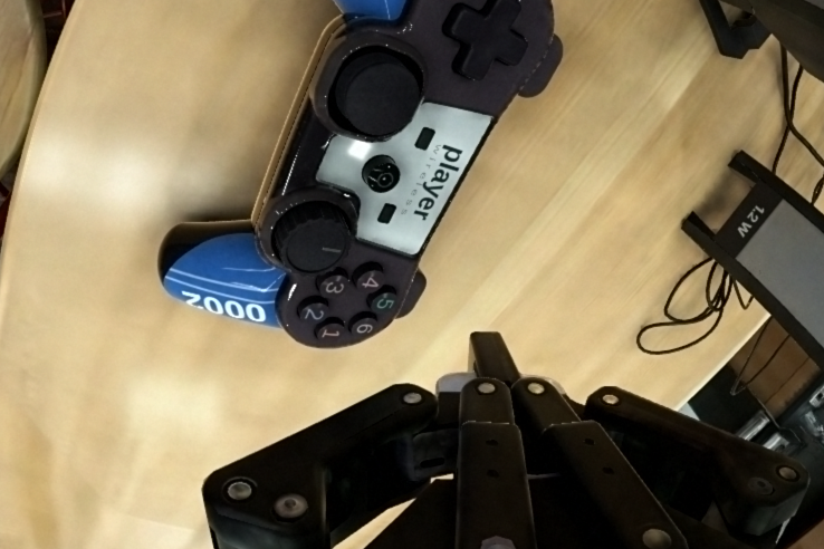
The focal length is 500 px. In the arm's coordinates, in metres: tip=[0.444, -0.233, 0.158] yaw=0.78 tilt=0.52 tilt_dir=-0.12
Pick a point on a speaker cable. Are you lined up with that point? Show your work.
Speaker cable: at (785, 89)
Where the gripper would land: (412, 236)
Error right in the image ≈ 0.232 m
Error up in the image ≈ 0.073 m
Image right, in the arm's axes = (cos(yaw), sin(yaw)) = (cos(0.78), sin(0.78)) = (0.711, 0.703)
Image up, in the arm's axes = (-sin(yaw), cos(yaw)) = (-0.703, 0.711)
Move = error right × image right + error up × image up = 0.232 × (0.711, 0.703) + 0.073 × (-0.703, 0.711) = (0.114, 0.215) m
Target = tip + move = (0.444, -0.233) + (0.114, 0.215) = (0.558, -0.018) m
Distance to move = √(0.114² + 0.215²) = 0.243 m
Lined up (within 0.02 m)? 0.243 ≥ 0.02, so no
